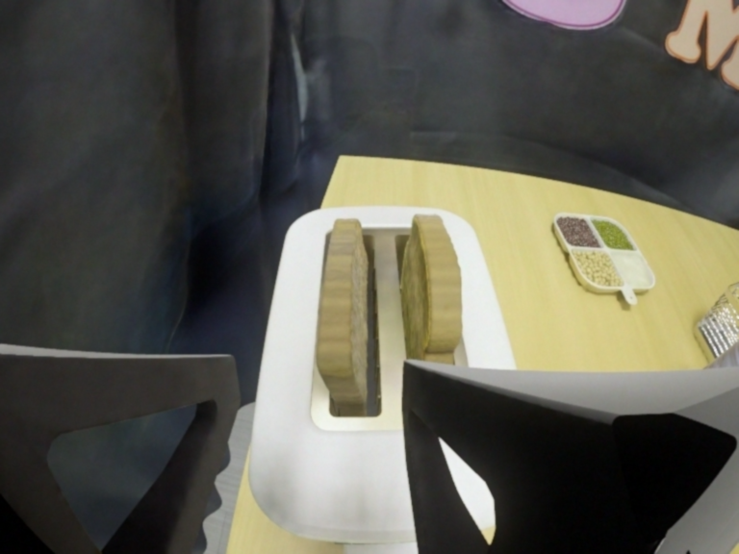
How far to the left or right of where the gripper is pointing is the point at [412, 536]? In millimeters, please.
32 millimeters to the right
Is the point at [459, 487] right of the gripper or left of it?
right
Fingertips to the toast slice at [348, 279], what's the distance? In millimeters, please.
~81 millimeters
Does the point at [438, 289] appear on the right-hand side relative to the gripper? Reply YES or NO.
YES
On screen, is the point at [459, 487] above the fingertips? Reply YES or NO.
NO
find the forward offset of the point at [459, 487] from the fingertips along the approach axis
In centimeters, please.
~3.2 centimeters
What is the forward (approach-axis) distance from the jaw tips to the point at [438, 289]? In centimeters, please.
~5.9 centimeters
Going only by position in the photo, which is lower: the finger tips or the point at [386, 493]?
the point at [386, 493]
